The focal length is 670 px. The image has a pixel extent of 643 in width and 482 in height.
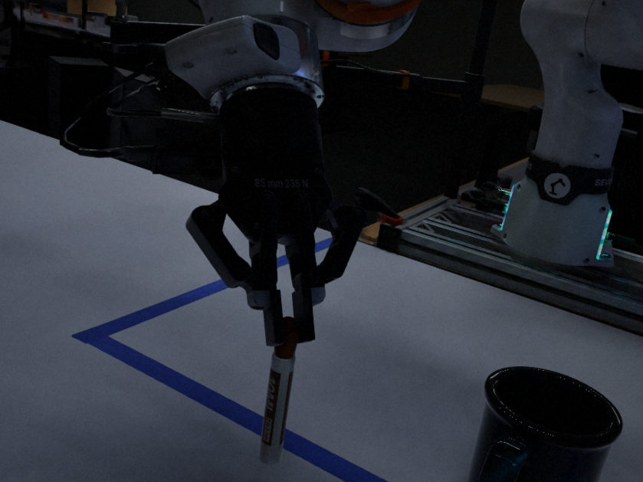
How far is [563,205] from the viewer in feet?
3.09

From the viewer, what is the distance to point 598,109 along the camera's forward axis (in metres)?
0.90

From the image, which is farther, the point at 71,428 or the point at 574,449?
the point at 71,428

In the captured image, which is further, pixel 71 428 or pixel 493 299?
pixel 493 299

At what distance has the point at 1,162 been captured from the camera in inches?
48.77

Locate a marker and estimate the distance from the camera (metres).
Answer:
(277, 410), 0.493 metres

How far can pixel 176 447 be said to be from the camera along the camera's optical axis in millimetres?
550

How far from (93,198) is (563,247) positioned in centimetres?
74.3

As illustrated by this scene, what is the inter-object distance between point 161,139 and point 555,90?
0.61 metres

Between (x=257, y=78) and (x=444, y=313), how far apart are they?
493 millimetres

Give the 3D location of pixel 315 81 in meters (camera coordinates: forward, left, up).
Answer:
(0.493, 0.004, 0.117)

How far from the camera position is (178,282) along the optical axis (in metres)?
0.85

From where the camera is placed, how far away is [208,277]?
0.88 meters

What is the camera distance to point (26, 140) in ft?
4.62

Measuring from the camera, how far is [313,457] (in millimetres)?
561

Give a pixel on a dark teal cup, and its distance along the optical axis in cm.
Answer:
[523, 439], 48.5 cm

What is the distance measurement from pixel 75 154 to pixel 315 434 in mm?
974

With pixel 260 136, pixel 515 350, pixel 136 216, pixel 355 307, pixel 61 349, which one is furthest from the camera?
pixel 136 216

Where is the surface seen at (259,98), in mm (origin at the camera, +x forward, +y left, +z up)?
(474, 44, 100)
